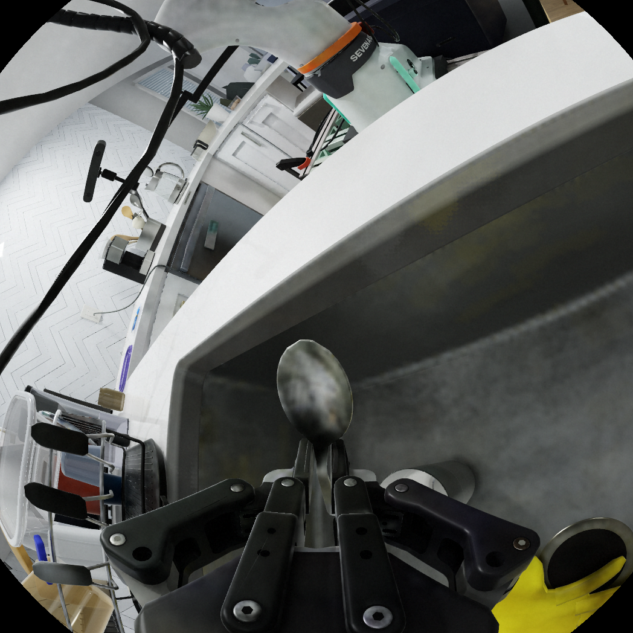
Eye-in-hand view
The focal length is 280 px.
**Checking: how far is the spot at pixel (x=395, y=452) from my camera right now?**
29.1 centimeters

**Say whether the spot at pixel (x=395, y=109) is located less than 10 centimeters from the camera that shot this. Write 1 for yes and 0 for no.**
0

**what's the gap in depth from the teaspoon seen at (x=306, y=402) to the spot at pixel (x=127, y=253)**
113.4 centimeters

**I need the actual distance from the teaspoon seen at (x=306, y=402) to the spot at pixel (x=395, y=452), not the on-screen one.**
23.0 centimeters

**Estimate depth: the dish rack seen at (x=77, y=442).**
16.3 centimeters

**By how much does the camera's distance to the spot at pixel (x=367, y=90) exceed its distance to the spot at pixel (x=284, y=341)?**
5.8 centimeters

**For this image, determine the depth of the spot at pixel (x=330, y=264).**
14.4 centimeters

